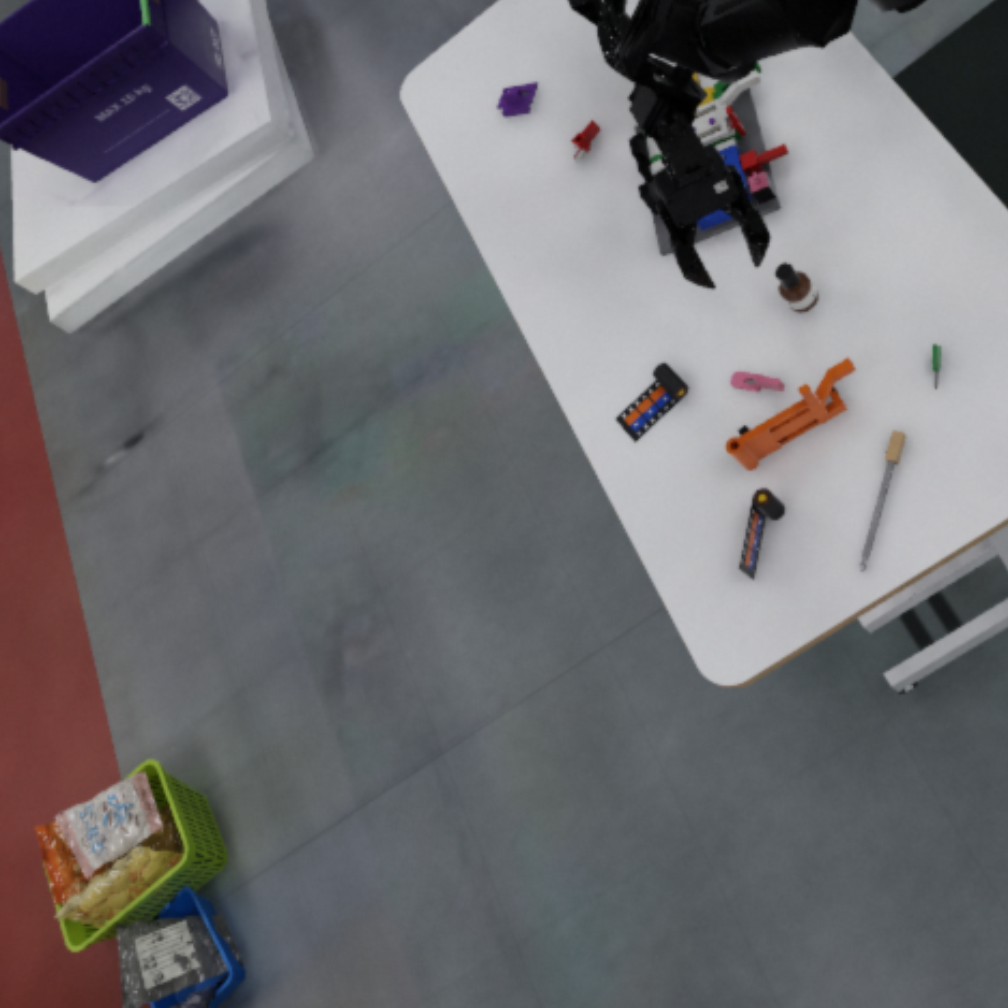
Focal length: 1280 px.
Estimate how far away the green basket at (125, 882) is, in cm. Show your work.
True size ≈ 28.1 cm
Opposite edges: (92, 798), (160, 910)
Apparent size = √((160 − 92)² + (910 − 798)²) = 131 px
Depth = focal length × true size / apparent size = 1280 × 28.1 / 131 = 274.6 cm
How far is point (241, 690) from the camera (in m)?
2.862
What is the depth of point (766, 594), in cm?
150.7
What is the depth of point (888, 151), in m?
1.638
